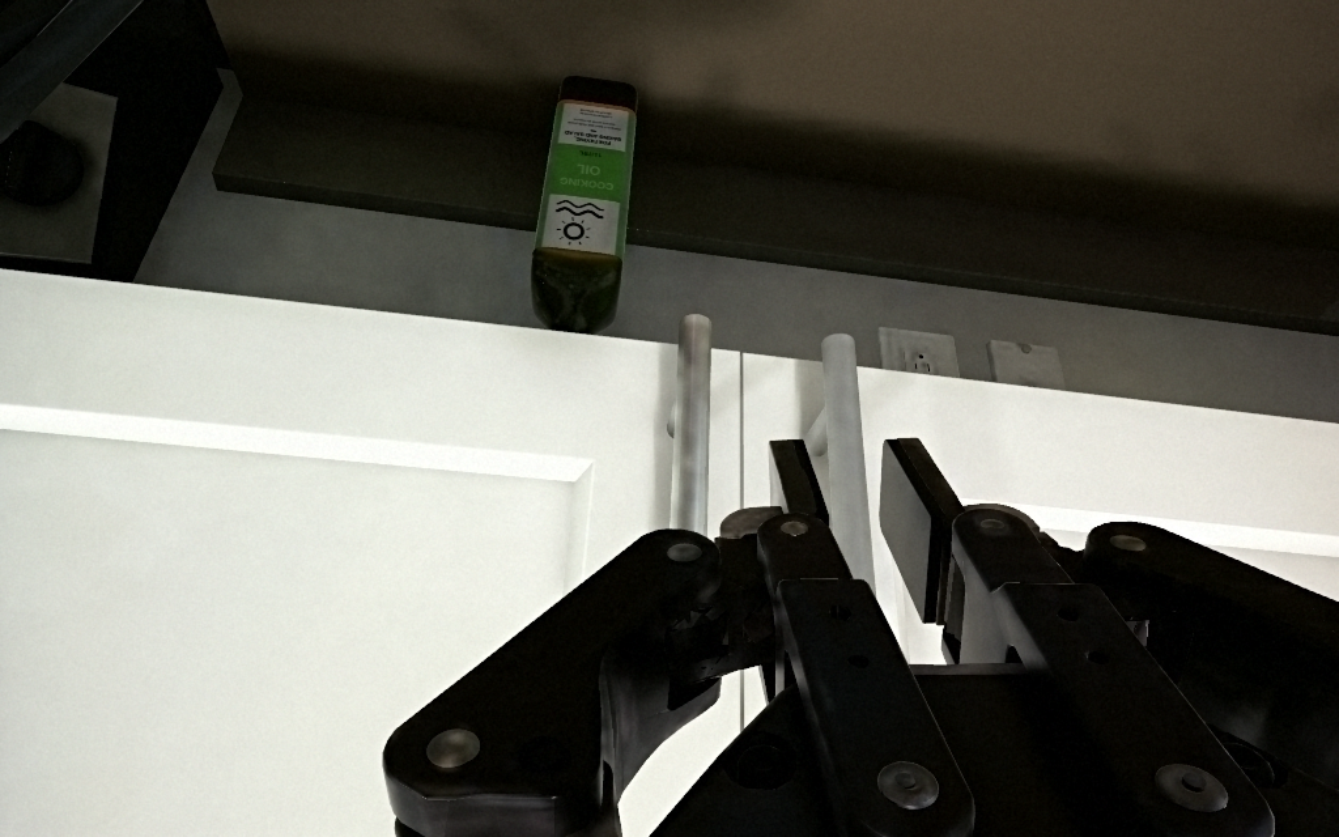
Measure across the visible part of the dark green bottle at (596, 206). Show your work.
Physical span ≈ 7.1 cm
Edge pixels: (541, 200), (627, 210)
Apparent span = √((627 − 541)² + (210 − 200)²) = 87 px
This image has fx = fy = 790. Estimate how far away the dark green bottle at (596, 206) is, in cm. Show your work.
Depth = focal length × physical span / apparent span = 790 × 7.1 / 87 = 64.5 cm
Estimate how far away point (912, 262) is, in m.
0.789
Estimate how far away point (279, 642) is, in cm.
24.8
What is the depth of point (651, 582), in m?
0.114
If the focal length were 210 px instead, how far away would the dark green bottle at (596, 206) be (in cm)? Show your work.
Depth = focal length × physical span / apparent span = 210 × 7.1 / 87 = 17.1 cm
